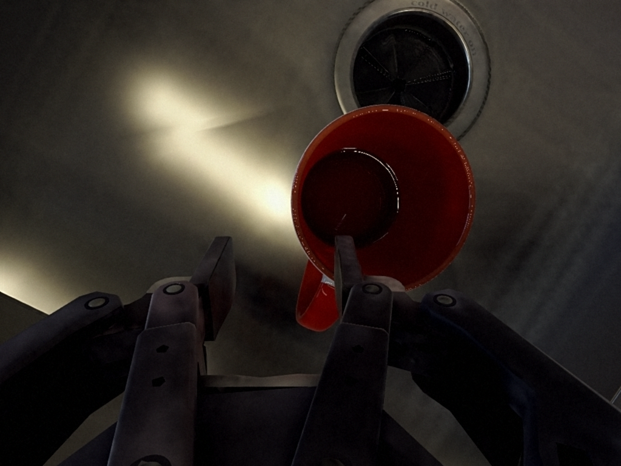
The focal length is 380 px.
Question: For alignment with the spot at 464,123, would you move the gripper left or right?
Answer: My answer: right.

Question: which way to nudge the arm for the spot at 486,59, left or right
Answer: Should be right.

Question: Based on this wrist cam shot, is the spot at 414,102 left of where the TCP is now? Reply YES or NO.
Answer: NO.

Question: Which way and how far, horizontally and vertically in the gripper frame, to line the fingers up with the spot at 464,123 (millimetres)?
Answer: It's 126 mm to the right and 32 mm up in the gripper's frame.

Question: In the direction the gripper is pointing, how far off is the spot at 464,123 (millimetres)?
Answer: It's 160 mm.

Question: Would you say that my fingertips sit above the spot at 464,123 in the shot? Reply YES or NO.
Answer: NO.

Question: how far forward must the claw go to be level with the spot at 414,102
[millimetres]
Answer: I'd say 188 mm.

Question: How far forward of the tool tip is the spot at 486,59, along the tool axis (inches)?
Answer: About 6.8 in along the axis.

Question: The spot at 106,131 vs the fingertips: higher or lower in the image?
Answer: In the image, the spot at 106,131 appears higher than the fingertips.

